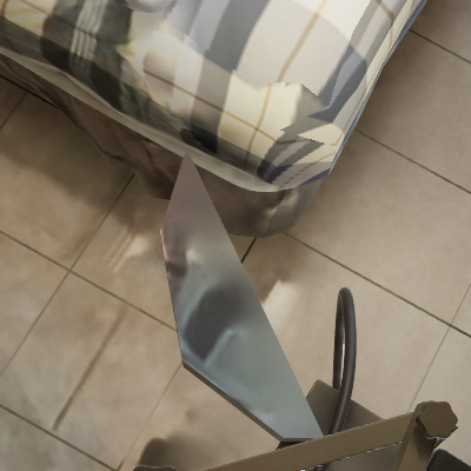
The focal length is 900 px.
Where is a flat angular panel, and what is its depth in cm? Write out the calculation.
Position in the image: (231, 336)
Opposite edges: (176, 329), (255, 292)
Apparent size = sqrt((255 - 176)**2 + (329 - 292)**2) = 87 px
Physical size ~ 11.1 cm
Depth = focal length * physical size / apparent size = 900 * 11.1 / 87 = 114.8 cm
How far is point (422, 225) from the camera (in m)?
2.10
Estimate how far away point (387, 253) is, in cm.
207.3
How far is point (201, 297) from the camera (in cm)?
115.1
